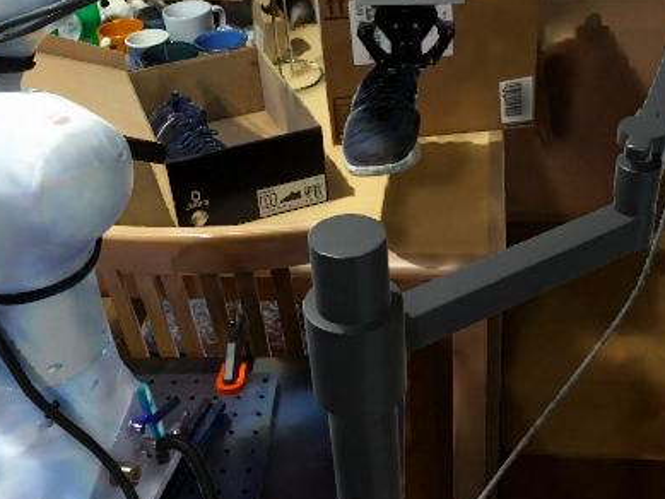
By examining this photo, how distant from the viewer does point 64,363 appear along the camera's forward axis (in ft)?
2.482

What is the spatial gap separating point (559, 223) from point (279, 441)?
1026 mm

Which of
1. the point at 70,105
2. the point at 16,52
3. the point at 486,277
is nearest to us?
the point at 486,277

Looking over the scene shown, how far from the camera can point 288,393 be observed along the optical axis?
1003mm

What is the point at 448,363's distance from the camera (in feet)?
4.699

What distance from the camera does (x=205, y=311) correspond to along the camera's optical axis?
1628mm

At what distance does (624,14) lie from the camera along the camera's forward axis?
169.2 cm

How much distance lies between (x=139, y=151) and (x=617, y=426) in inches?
34.30

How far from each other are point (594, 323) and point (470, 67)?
18.56 inches

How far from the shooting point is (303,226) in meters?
1.097

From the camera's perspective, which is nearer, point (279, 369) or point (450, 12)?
point (279, 369)

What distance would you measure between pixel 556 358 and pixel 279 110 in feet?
1.964

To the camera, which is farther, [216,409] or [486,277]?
[216,409]

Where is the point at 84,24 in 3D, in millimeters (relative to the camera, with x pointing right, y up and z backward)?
(-466, 423, -1727)

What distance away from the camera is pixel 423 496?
1848mm

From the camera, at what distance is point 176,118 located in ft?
4.582

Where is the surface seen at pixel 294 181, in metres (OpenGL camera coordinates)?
(-0.053, 0.095, -1.292)
